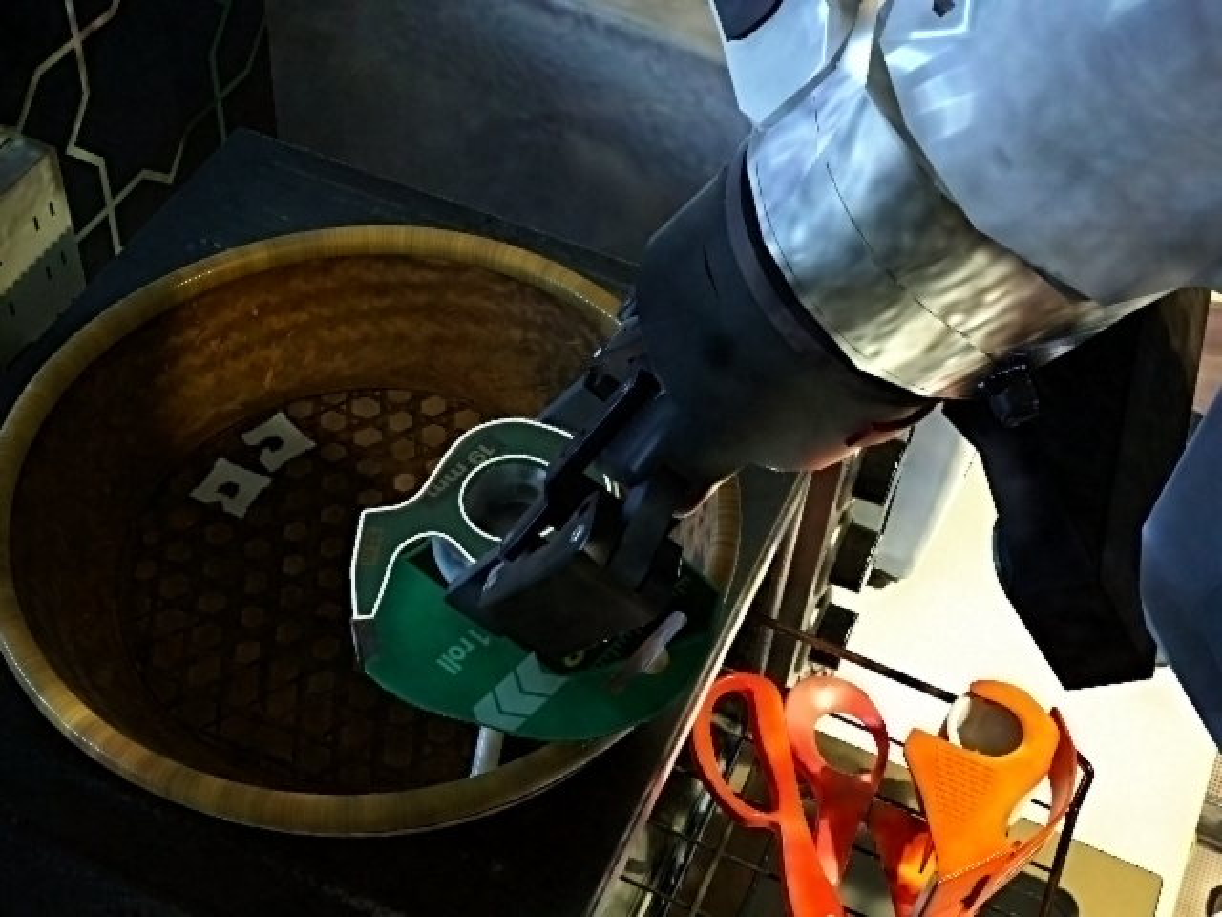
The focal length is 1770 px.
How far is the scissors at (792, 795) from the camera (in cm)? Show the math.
Physical size ≈ 6.6 cm
Edges: (708, 792), (872, 799)
Apparent size = sqrt((872 - 708)^2 + (799 - 792)^2) = 164 px
Depth = focal length * physical size / apparent size = 1770 * 6.6 / 164 = 71.2 cm
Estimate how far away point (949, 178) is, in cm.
33.9
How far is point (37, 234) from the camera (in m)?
0.844
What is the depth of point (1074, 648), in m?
0.399
